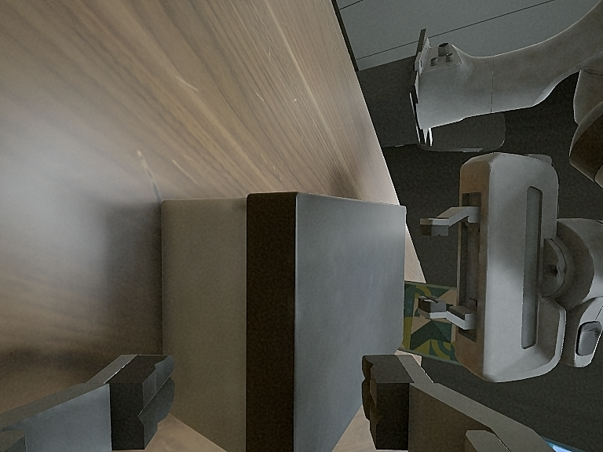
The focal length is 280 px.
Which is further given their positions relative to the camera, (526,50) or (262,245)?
(526,50)

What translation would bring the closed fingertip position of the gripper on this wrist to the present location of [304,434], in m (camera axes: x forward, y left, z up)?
(0.012, -0.012, -0.028)

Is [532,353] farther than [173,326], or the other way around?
[532,353]

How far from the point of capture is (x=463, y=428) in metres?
0.059

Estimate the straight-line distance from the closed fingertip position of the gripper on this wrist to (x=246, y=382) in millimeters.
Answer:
24

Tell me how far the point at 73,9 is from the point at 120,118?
40 mm

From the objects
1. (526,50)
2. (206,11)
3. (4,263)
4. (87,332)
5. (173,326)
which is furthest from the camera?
(526,50)

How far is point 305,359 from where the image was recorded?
0.102 metres

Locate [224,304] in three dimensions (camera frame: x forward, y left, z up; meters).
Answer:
(0.117, 0.032, -0.033)

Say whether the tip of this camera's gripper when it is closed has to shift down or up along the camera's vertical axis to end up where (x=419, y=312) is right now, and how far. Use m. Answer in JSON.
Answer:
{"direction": "down", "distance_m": 0.031}

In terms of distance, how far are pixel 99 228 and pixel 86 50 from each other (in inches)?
2.81

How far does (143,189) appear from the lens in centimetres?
13.3

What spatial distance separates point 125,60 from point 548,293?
34.3 cm

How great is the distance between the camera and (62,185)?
108 mm

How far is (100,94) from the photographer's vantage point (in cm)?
11.8

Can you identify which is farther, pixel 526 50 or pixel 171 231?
pixel 526 50

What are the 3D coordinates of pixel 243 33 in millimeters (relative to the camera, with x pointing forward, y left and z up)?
(185, 38, 126)

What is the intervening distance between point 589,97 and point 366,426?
2.286 feet

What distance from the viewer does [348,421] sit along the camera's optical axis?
13.8 cm

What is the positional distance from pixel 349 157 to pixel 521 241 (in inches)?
7.38

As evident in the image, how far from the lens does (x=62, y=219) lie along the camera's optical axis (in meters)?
0.108

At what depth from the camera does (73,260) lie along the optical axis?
11.1cm

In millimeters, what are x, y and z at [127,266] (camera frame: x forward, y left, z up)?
(129, 79, -18)

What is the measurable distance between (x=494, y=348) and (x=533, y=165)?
0.161 m

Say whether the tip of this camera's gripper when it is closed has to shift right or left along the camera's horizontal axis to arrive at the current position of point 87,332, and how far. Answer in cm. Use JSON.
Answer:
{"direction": "left", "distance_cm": 7.7}

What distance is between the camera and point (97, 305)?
11.9 centimetres

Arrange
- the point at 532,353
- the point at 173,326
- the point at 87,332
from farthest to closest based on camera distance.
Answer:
the point at 532,353 → the point at 173,326 → the point at 87,332
